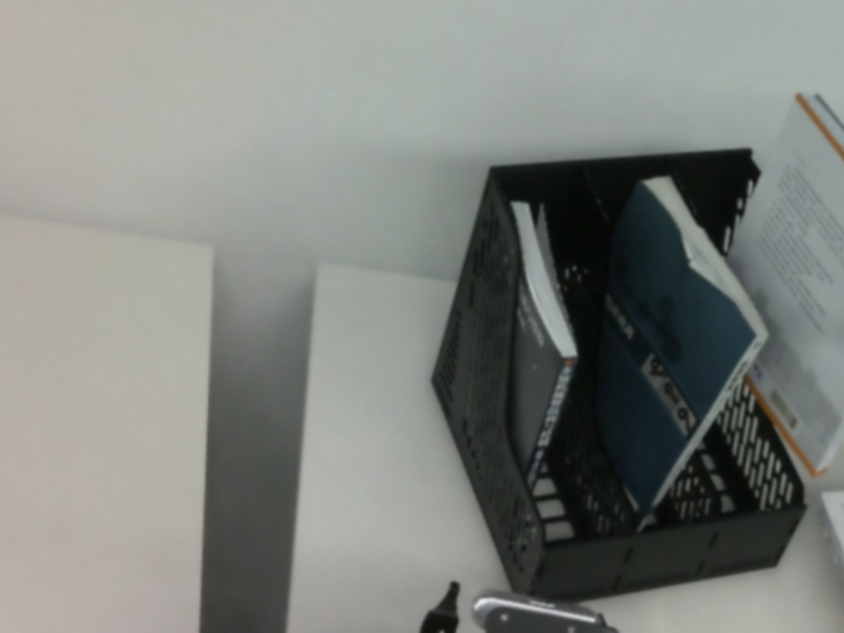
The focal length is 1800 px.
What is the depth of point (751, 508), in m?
1.618
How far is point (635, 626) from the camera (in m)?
1.510
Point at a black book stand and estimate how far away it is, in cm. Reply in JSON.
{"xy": [673, 545], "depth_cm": 149.8}
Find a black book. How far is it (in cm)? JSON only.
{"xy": [546, 344], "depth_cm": 139.7}
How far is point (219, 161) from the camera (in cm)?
163.7
